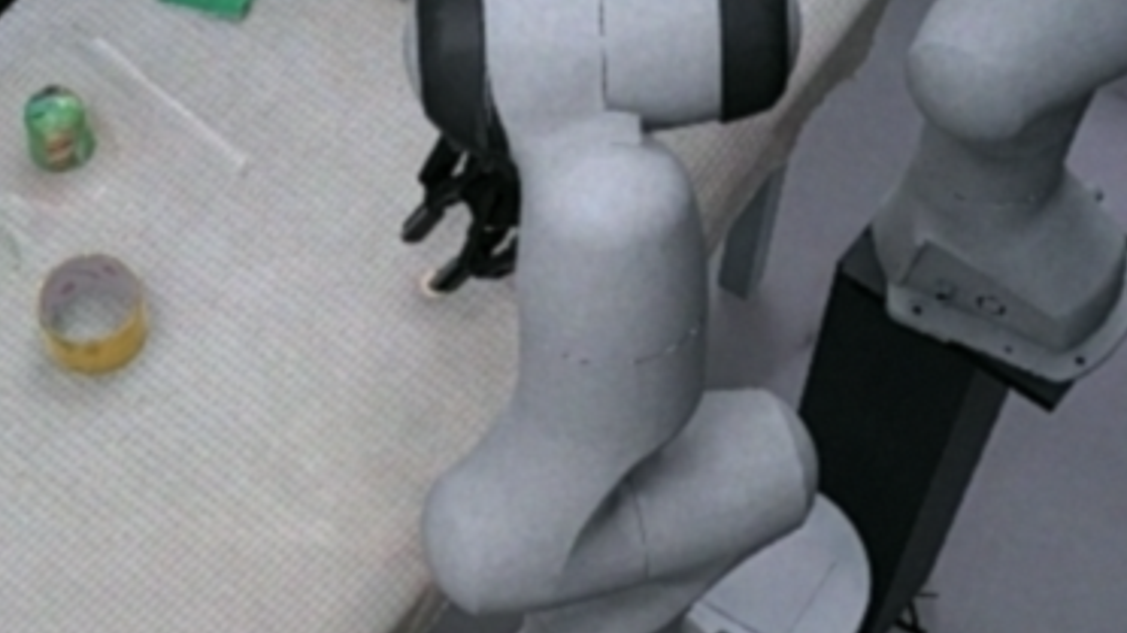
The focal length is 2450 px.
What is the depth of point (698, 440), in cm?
152.0
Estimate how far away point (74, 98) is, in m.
2.070
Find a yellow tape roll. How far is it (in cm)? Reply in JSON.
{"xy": [74, 268], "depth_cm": 201.7}
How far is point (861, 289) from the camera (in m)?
2.006
